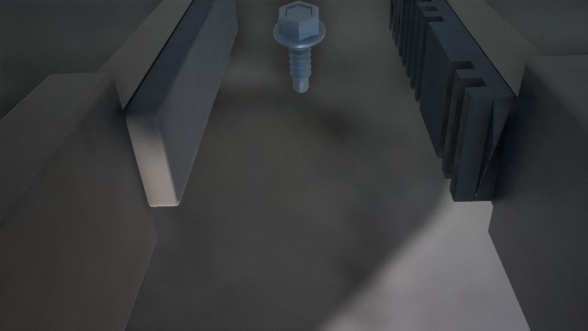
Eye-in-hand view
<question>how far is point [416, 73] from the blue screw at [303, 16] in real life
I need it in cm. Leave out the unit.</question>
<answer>4</answer>
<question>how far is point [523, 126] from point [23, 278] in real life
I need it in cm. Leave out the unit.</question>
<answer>4</answer>
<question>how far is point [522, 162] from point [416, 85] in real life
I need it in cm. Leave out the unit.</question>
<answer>3</answer>
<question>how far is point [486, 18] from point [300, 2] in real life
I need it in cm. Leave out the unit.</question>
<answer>5</answer>
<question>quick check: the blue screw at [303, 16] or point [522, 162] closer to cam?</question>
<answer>point [522, 162]</answer>
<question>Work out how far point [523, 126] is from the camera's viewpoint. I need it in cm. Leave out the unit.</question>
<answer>4</answer>
